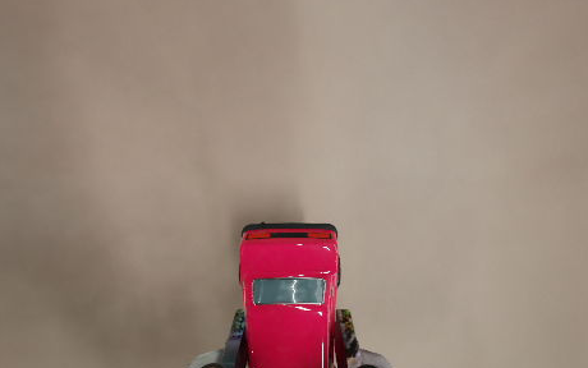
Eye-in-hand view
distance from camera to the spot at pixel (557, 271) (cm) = 22.2
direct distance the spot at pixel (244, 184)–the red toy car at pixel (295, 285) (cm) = 9.3
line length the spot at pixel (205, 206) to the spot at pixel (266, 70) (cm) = 9.5
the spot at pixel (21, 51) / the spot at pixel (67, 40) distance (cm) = 2.9
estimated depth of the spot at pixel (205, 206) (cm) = 21.8
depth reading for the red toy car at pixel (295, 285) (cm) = 13.8
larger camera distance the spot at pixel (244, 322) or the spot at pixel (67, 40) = spot at pixel (67, 40)
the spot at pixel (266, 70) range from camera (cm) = 19.6
